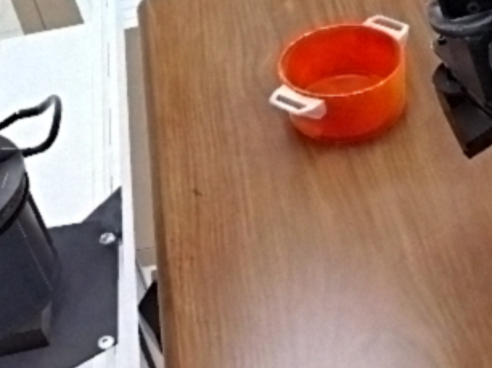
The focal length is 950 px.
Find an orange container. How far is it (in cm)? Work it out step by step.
Pixel: (352, 89)
Edge pixels: (279, 75), (404, 81)
Apparent span = √((404 − 279)² + (81 − 75)²) = 125 px
True span ≈ 8.4 cm
Depth = focal length × true span ÷ apparent span = 950 × 8.4 ÷ 125 = 63.8 cm
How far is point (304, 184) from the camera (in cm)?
61.8
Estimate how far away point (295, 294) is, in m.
0.549
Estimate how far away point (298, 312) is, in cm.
54.0
